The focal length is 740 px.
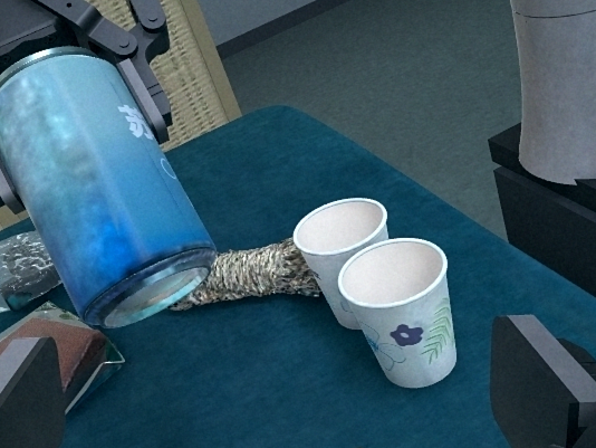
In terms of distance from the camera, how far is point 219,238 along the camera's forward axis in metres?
0.77

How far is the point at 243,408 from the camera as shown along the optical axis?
54.3 centimetres

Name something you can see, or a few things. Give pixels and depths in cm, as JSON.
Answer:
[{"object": "clear plastic bag", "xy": [9, 261], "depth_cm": 81.4}, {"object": "white paper cup", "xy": [413, 333], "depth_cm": 47.3}, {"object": "blue can", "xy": [133, 216], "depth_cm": 29.5}]

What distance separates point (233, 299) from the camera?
665 millimetres

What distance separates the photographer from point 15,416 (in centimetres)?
11.9

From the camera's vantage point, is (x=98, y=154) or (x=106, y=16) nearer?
(x=98, y=154)

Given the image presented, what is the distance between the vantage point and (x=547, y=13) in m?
0.56

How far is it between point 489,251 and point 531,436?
495 millimetres

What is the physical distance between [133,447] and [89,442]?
0.04m

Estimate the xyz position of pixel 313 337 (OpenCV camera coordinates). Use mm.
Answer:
(12, 90, 585)

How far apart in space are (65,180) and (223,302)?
0.38 meters

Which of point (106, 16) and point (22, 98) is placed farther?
point (106, 16)

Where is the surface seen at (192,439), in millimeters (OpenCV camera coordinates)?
(-76, 156, 532)

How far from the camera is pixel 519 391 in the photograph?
0.13 m

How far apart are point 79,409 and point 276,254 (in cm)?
20.6

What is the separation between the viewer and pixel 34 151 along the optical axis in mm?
303

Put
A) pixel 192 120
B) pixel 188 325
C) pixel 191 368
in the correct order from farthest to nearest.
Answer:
pixel 192 120
pixel 188 325
pixel 191 368

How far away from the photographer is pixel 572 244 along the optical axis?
646 millimetres
